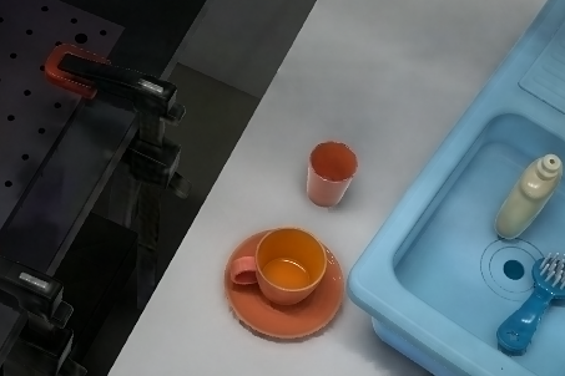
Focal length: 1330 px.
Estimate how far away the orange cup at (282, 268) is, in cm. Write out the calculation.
True size ≈ 6.1 cm
Edges: (259, 287), (318, 239)
Apparent size = √((318 - 259)² + (287 - 239)²) = 76 px
Depth = focal length · true size / apparent size = 1330 · 6.1 / 76 = 106.7 cm
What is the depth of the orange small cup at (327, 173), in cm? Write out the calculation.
True size ≈ 3.7 cm
Edges: (309, 164), (348, 184)
Apparent size = √((348 - 309)² + (184 - 164)²) = 44 px
Depth = focal length · true size / apparent size = 1330 · 3.7 / 44 = 111.8 cm
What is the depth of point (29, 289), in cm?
89.9
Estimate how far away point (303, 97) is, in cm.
120.0
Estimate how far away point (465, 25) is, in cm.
127.4
